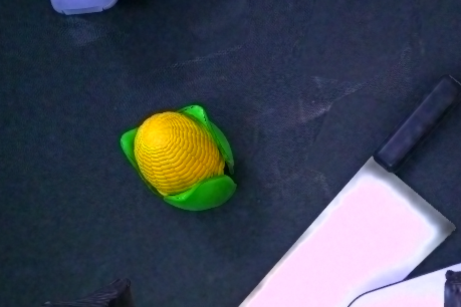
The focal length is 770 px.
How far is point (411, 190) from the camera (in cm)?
38.7
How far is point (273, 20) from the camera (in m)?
0.431
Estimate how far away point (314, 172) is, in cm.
40.8
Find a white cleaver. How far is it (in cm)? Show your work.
Location: (371, 249)
Edges: (336, 195), (417, 266)
Apparent size = sqrt((417 - 336)**2 + (266 - 195)**2) = 108 px
Real size ~ 5.5 cm
Distance = focal length * real size / apparent size = 770 * 5.5 / 108 = 39.2 cm
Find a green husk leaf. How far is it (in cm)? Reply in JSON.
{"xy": [194, 109], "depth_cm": 37.0}
